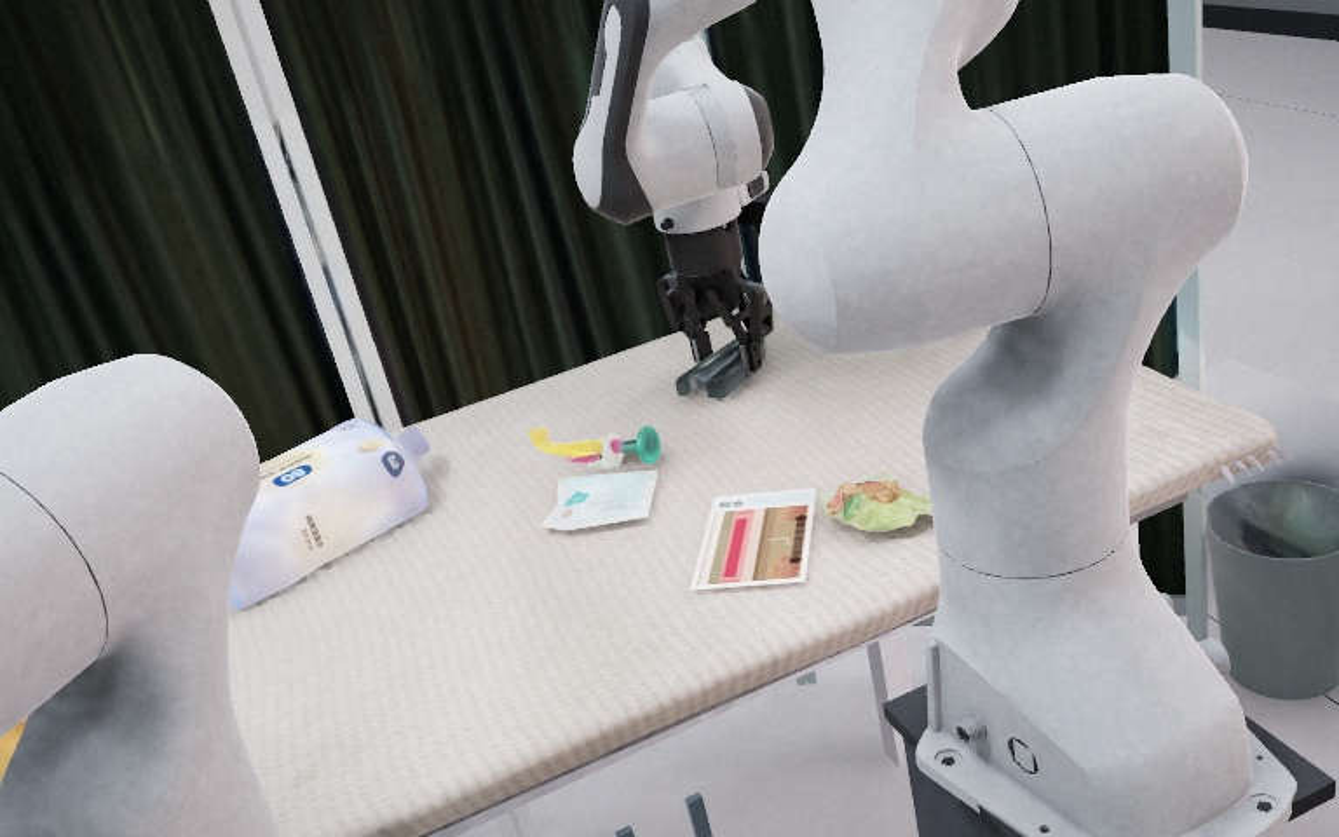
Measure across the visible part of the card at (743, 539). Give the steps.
Actual size ≈ 9.1 cm
Endpoints: (702, 543), (810, 534)
Size in pixels = √((810 − 702)² + (543 − 534)²) = 108 px
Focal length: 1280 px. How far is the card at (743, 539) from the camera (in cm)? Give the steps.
Depth = focal length × actual size ÷ size in pixels = 1280 × 9.1 ÷ 108 = 107.9 cm
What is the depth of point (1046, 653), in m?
0.707
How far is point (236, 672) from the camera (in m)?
1.051
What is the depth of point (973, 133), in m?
0.620
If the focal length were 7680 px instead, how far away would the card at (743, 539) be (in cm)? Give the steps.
Depth = focal length × actual size ÷ size in pixels = 7680 × 9.1 ÷ 108 = 647.1 cm
